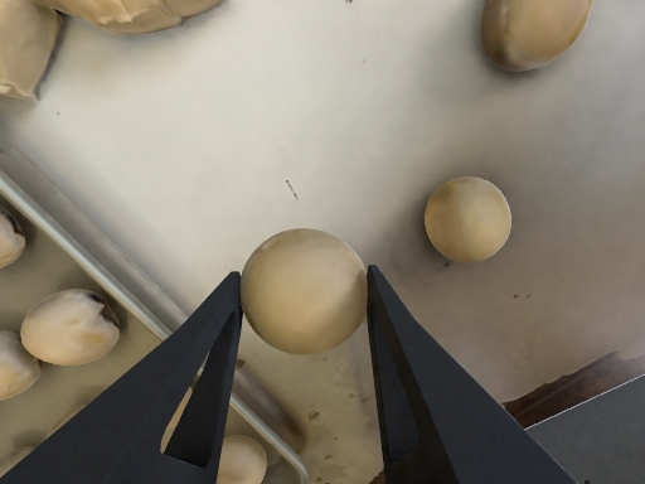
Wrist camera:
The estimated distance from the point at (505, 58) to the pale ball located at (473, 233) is 10 centimetres.
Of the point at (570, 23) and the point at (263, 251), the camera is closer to the point at (263, 251).
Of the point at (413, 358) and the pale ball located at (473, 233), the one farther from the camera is the pale ball located at (473, 233).
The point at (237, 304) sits 11 centimetres from the camera.
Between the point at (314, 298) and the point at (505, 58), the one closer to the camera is the point at (314, 298).
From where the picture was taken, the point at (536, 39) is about 14 centimetres away.
